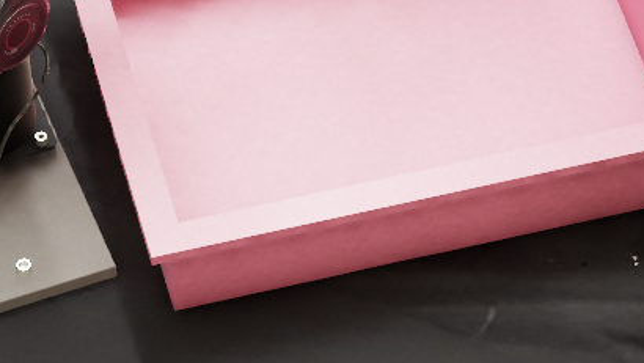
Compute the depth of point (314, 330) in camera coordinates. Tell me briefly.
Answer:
Estimated at 2.47 metres.
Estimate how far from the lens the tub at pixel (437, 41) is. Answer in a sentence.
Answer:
The depth is 2.61 metres.
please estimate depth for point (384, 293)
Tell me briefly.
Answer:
2.48 metres or so.
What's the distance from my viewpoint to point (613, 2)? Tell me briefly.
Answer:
About 2.63 metres from the camera.
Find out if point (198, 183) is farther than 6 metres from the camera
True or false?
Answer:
false
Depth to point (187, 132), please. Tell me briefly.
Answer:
Roughly 2.56 metres.
